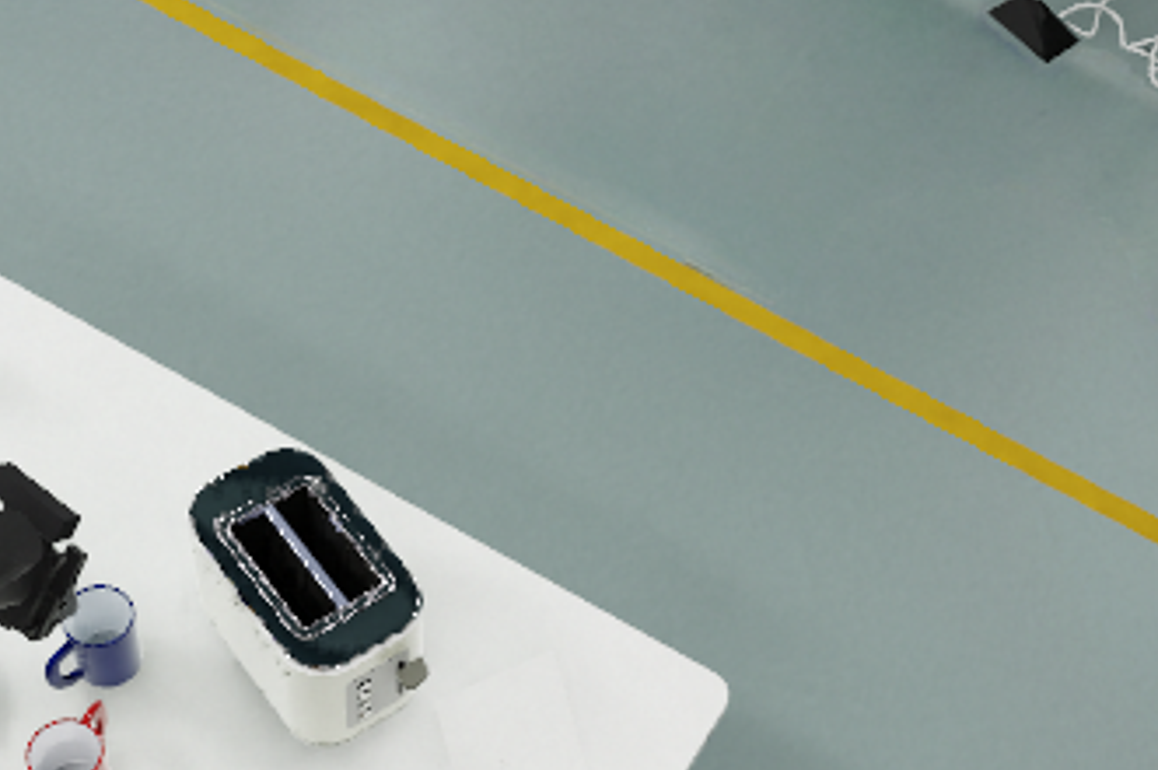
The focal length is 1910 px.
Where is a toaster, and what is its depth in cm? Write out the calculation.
Location: (264, 596)
Opposite edges: (221, 476), (396, 713)
Span in pixels = √((396 − 221)² + (713 − 476)²) = 295 px
Actual span ≈ 29.7 cm
Distance from the camera = focal length × actual span / span in pixels = 1910 × 29.7 / 295 = 192.3 cm
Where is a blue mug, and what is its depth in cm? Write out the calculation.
Location: (117, 656)
Opposite edges: (94, 585), (94, 685)
Span in pixels = 685 − 585 = 100 px
Actual span ≈ 10.3 cm
Distance from the camera = focal length × actual span / span in pixels = 1910 × 10.3 / 100 = 196.7 cm
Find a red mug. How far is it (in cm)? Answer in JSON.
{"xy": [71, 761], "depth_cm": 191.1}
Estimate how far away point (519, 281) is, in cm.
334.3
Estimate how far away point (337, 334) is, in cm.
322.6
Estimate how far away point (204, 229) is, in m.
3.303
